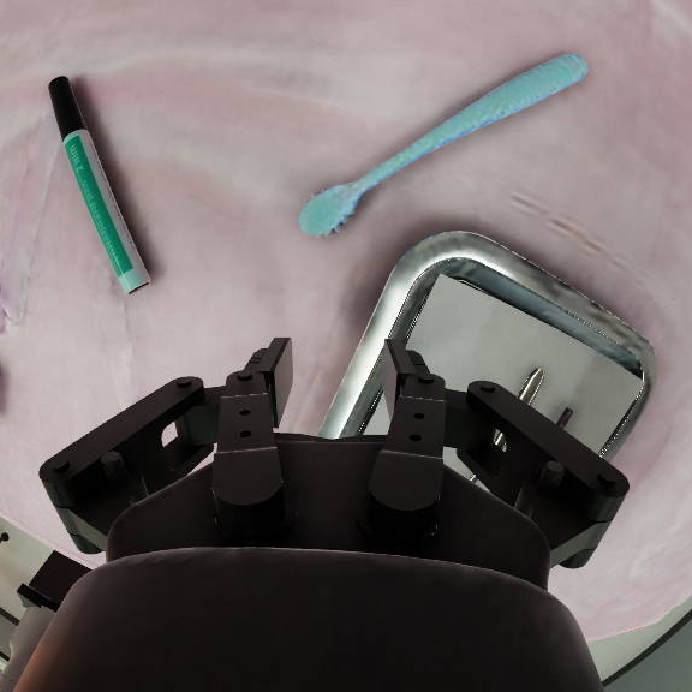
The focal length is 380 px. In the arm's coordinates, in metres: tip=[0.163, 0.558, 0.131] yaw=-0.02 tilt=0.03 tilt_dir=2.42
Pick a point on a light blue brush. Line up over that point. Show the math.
Light blue brush: pixel (544, 82)
Spot straight below the gripper: (341, 334)
Gap right in the picture: about 0.101 m
Gap up in the picture: about 0.136 m
Picture right, in the arm's axes = (cos(yaw), sin(yaw)) = (cos(-0.02), sin(-0.02)) = (1.000, -0.020)
Picture up, in the arm's axes = (-sin(yaw), cos(yaw)) = (0.020, 1.000)
Move = gap right * picture right + gap up * picture up = 0.101 * (1.000, -0.020) + 0.136 * (0.020, 1.000) = (0.104, 0.134) m
Goal = tip + move = (0.163, 0.558) + (0.104, 0.134) = (0.267, 0.692) m
Length of the move = sqrt(0.104^2 + 0.134^2) = 0.170 m
Lined up to begin with (within 0.02 m)? 0.170 >= 0.02, so no
